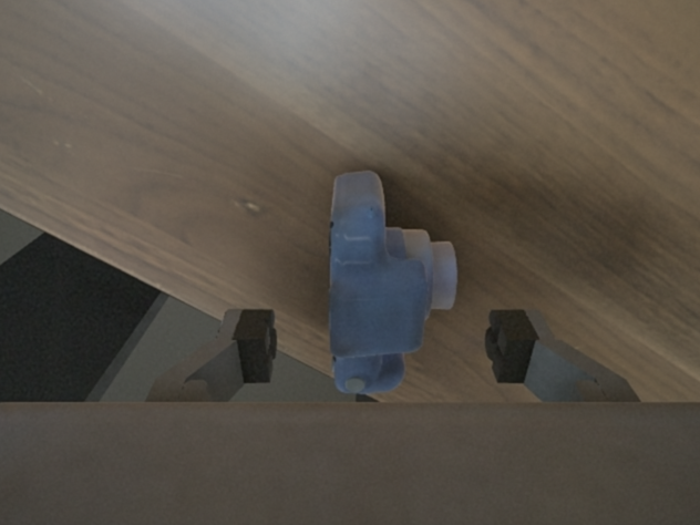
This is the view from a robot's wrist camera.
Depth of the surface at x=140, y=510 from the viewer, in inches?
3.2 inches
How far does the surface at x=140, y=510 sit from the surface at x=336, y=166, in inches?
5.4 inches
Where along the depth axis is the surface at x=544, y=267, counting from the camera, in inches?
8.1 inches
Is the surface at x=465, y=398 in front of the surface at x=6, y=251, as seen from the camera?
yes
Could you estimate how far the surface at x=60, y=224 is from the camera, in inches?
8.1 inches
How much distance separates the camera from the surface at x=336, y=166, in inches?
7.4 inches
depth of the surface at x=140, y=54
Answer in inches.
6.7 inches
